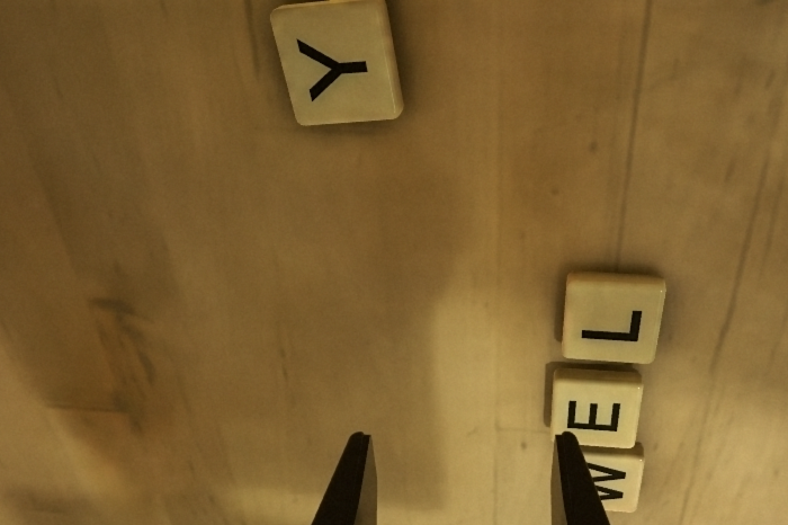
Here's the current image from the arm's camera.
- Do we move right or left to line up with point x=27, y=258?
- left
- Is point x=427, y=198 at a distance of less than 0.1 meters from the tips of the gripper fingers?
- yes
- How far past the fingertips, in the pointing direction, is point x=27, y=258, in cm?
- 5.9 centimeters
